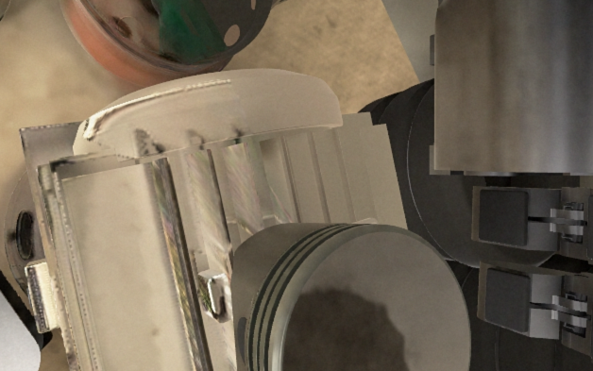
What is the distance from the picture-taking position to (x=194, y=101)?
0.560 ft

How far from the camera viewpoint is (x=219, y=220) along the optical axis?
0.159 meters

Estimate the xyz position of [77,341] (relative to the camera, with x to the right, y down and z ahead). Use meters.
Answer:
(-0.098, 0.070, 0.179)

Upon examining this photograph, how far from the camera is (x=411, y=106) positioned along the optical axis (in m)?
1.525

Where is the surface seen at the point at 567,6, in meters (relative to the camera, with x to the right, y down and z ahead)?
(0.022, -0.014, 0.033)

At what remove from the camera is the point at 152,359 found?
166mm

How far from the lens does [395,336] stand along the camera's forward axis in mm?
116

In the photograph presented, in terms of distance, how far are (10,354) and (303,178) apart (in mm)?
970

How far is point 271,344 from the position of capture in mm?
101

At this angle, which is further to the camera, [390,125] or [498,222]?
[390,125]

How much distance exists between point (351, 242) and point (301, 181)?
8.0 cm

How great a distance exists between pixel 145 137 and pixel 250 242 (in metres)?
0.067

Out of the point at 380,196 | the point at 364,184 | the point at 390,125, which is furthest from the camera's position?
the point at 390,125

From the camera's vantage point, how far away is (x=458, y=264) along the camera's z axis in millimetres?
1921

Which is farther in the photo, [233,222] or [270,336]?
[233,222]

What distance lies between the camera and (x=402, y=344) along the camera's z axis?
11.7 centimetres

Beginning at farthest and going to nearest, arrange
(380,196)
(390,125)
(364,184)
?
(390,125)
(380,196)
(364,184)

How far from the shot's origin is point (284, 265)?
0.114 m

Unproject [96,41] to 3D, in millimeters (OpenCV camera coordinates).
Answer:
(-640, -462, 1262)

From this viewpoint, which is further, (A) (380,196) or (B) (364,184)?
(A) (380,196)

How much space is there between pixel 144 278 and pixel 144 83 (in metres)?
1.357

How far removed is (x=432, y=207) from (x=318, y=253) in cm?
131.6

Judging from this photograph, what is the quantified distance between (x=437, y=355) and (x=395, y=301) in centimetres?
2.2
